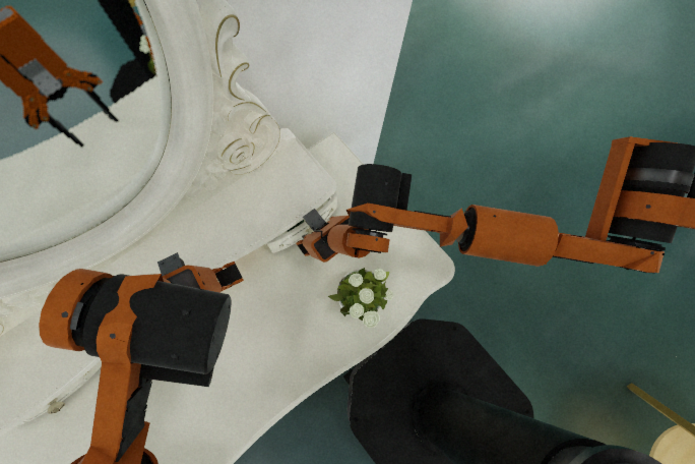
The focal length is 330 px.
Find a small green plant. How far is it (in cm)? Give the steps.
Position in the image: (365, 285)
Endpoints: (341, 279), (385, 305)
Apparent size = sqrt((385 - 341)^2 + (305 - 279)^2) = 51 px
Real size: about 10.3 cm
Distance = focal length * real size / apparent size = 330 * 10.3 / 51 = 66.6 cm
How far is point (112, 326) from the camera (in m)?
0.193
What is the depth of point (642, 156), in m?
0.362
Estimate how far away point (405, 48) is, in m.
1.903
